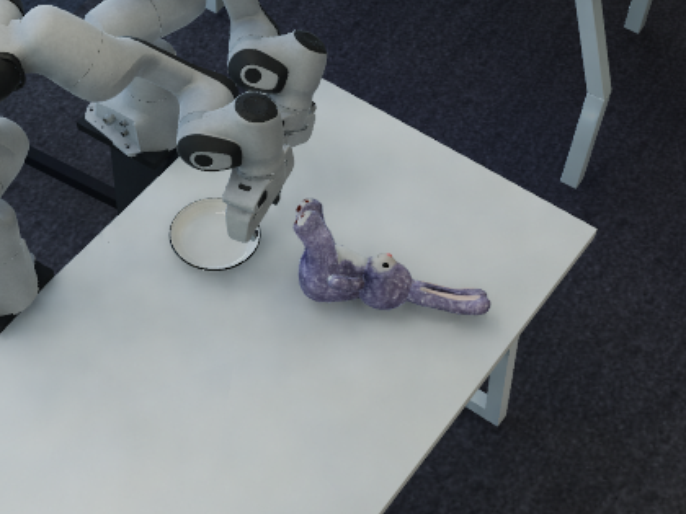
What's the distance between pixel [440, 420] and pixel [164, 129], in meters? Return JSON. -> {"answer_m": 0.84}
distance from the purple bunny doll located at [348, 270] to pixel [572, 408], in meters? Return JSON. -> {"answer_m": 1.06}
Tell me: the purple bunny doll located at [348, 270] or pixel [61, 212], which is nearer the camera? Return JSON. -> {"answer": "purple bunny doll located at [348, 270]"}
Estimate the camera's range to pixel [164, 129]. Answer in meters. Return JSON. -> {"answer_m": 2.94}
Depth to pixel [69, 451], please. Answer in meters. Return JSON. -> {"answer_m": 2.56}
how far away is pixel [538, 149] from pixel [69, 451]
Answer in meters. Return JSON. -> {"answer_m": 1.94}
